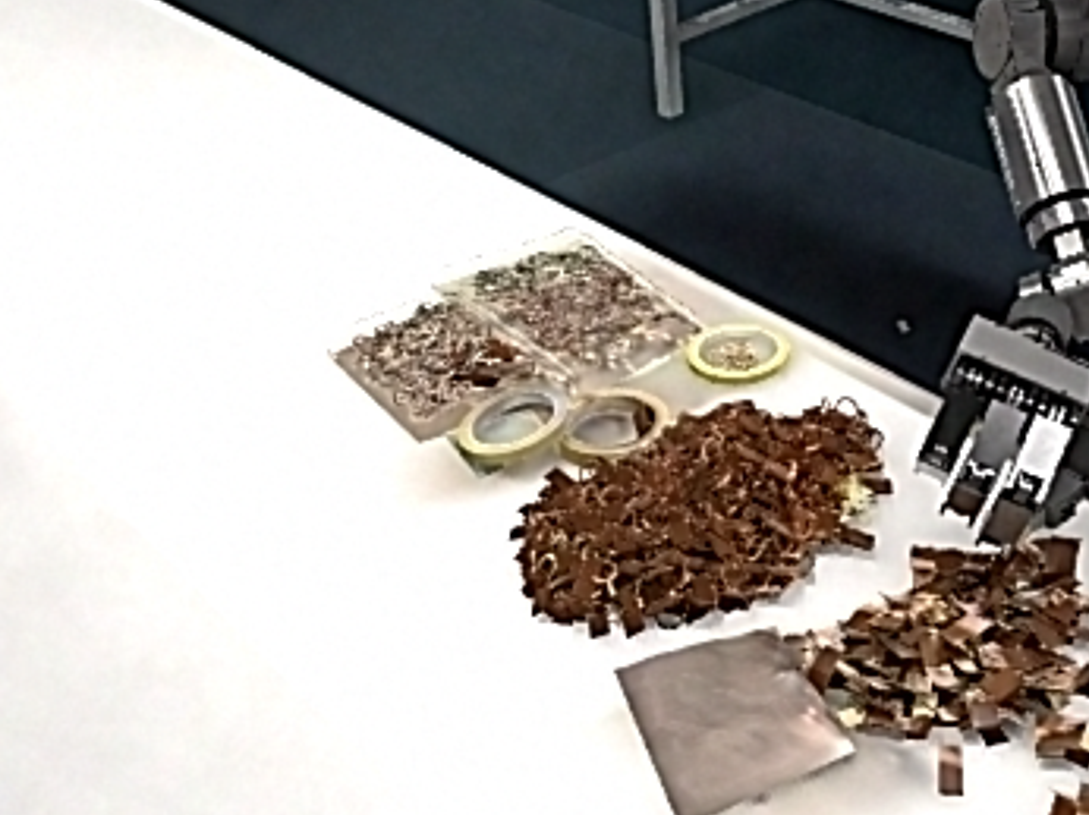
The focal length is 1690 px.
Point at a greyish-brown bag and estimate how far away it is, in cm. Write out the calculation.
Location: (753, 706)
Edge pixels: (648, 749), (809, 683)
Size in pixels = sqrt((809 - 648)^2 + (749 - 683)^2) = 174 px
True size: about 11.8 cm
Depth = focal length * true size / size in pixels = 1690 * 11.8 / 174 = 114.6 cm
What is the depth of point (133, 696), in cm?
122.6
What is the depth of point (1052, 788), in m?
1.065
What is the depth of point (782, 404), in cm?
146.2
